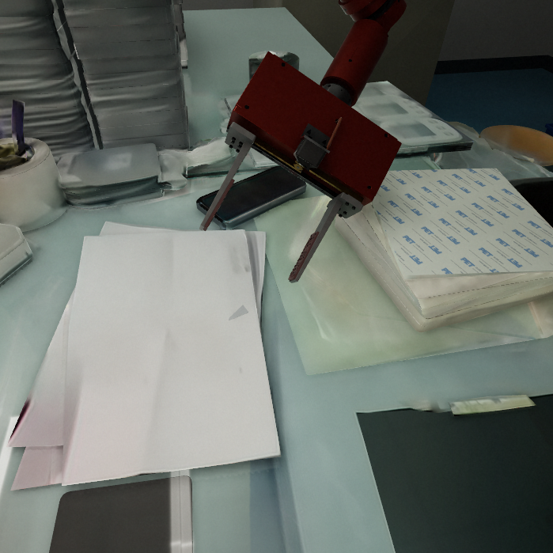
What's the camera depth reading for the orange-brown disc near (x=552, y=153), in inches? Roughly is fine.
51 inches
quick check: the spot at (x=399, y=57) or the white round container near (x=32, y=187) closer to cam?
The white round container near (x=32, y=187)
The spot at (x=544, y=188) is how far from the camera, in inches? Roughly is fine.
40 inches
How far does the spot at (x=80, y=18) lie from the point of view of this shot, in inches? Roughly is fine.
21 inches
